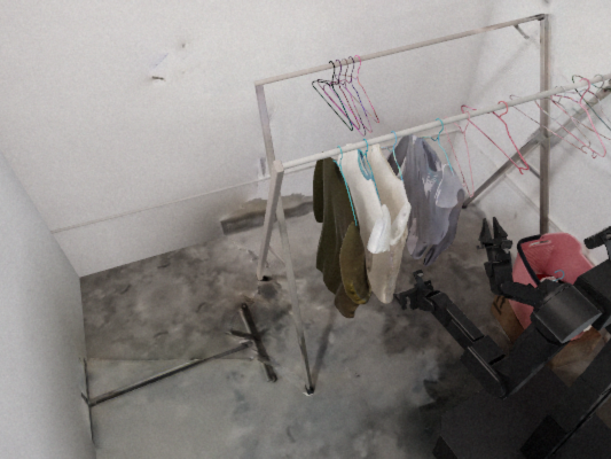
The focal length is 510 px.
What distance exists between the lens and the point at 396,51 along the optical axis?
2053 mm

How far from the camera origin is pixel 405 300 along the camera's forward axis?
1832 mm

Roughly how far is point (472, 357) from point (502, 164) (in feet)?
4.96

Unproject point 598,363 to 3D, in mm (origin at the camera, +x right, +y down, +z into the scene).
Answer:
(841, 383, 1475)

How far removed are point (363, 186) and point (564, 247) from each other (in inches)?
48.93

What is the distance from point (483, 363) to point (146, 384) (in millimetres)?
1673

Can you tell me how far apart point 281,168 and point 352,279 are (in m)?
0.49

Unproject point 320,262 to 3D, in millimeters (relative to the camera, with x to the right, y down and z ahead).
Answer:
(64, 140, 2172)

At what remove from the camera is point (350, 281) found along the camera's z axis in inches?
71.88

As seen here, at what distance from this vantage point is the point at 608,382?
1.47m

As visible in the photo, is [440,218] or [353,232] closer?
[353,232]

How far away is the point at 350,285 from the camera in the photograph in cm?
184.1

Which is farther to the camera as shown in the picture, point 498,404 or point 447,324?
point 498,404

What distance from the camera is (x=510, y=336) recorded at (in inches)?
102.87

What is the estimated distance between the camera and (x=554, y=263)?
8.235 feet

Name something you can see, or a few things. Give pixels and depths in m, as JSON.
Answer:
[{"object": "olive garment", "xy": [346, 264], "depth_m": 1.755}, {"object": "metal clothes rack", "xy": [275, 168], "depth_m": 1.601}]

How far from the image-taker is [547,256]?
2.49 m

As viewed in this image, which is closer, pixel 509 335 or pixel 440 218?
pixel 440 218
